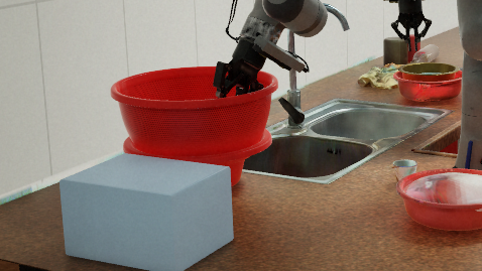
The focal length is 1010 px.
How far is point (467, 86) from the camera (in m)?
2.394
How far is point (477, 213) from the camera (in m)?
2.053
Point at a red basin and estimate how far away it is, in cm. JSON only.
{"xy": [440, 95], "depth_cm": 316.7}
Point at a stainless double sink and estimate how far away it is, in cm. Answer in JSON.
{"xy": [366, 131], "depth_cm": 318.5}
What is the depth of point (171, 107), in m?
2.194
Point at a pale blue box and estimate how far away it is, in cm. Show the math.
Pixel: (158, 204)
Edge pixels: (61, 202), (232, 224)
Size in pixels = √((232 − 61)² + (224 − 202)²) = 172 px
True size ≈ 33.6 cm
Depth = focal length × true size / size in pixels = 1010 × 33.6 / 172 = 197.3 cm
